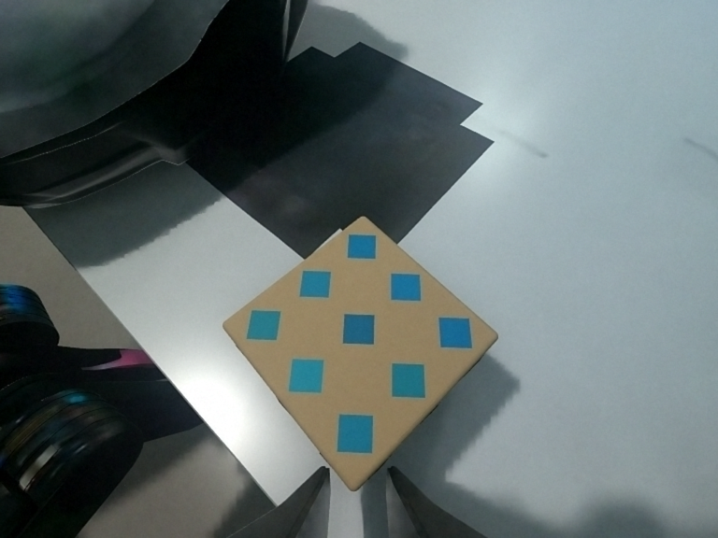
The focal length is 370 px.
What's the depth to the tan patterned cube at <352, 332>? Around 4.1 inches.
What's the depth to point <81, 106>? Around 5.7 inches.
What's the depth to point <284, 166>? Around 8.3 inches.
What's the depth to point <117, 169>? Around 7.5 inches.
What's the depth to point <56, 359>? Around 17.2 inches.
What's the depth to point <330, 221>? Around 7.6 inches.
Need depth of point <10, 294> from the camera. Around 16.7 inches.
